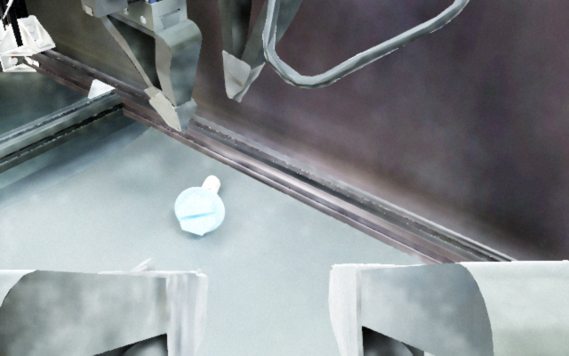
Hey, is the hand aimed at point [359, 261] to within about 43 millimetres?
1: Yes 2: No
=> 2
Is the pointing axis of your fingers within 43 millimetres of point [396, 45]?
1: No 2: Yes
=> 1
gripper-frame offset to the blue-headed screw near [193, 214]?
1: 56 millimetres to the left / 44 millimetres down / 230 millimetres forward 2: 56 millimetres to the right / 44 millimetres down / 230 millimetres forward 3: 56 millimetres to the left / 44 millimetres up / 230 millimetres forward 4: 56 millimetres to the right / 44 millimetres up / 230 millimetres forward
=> 1
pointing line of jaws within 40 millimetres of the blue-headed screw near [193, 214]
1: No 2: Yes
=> 1
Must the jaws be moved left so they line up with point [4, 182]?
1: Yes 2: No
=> 1
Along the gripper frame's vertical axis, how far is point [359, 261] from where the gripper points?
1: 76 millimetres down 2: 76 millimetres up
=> 1
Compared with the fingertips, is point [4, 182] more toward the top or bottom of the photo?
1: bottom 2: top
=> 2
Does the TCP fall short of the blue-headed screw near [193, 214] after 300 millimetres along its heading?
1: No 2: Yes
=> 1
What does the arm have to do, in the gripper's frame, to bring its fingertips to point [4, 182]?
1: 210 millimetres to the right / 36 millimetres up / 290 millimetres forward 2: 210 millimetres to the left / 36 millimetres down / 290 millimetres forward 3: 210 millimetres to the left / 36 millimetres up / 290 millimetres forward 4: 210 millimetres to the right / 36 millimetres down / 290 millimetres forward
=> 2
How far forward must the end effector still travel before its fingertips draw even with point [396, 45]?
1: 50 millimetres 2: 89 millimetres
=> 1
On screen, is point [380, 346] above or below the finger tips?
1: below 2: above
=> 1
